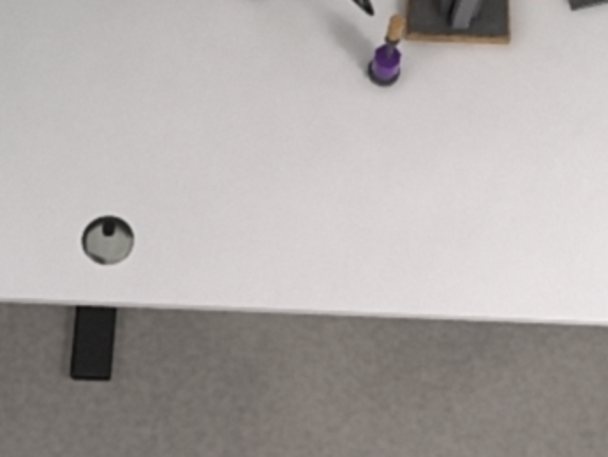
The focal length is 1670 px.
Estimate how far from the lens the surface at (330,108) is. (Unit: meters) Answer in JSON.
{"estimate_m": 2.33}
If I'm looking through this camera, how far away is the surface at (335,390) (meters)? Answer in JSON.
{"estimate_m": 2.97}
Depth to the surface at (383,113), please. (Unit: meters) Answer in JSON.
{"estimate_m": 2.33}
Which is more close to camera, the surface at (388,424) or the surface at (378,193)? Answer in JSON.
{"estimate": "surface at (378,193)"}
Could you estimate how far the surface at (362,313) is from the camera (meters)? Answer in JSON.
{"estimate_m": 2.25}
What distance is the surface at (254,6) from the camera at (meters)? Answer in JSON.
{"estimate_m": 2.37}
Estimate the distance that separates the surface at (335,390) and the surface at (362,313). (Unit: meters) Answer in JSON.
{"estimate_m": 0.73}
